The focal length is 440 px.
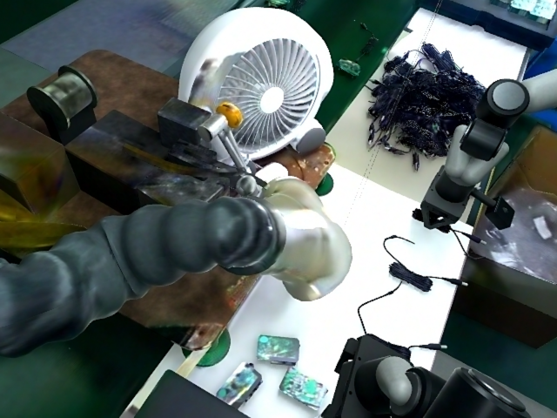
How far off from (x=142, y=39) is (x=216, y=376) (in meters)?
0.880

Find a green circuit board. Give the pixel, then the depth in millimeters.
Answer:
[307, 386], 654 millimeters

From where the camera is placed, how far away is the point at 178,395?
1.814 ft

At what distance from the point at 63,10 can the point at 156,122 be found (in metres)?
0.595

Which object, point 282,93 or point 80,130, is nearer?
point 282,93

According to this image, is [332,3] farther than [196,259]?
Yes

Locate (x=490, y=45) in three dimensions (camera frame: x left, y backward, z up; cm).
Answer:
(-63.0, -131.4, 48.5)

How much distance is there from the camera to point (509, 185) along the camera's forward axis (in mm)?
1679

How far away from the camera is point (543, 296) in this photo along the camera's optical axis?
1343 millimetres

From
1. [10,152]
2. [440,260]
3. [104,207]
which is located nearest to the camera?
[10,152]

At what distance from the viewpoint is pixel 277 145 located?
80.8cm

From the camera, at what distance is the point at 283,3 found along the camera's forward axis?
1315 mm

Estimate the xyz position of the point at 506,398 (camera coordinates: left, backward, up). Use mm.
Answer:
(-169, -328, -141)

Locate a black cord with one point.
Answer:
(471, 237)

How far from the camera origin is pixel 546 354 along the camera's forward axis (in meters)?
1.544

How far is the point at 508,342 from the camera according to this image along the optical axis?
5.103 ft

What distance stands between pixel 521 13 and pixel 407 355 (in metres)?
1.167

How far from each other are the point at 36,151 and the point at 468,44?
119.4 cm

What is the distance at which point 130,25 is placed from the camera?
1176 millimetres
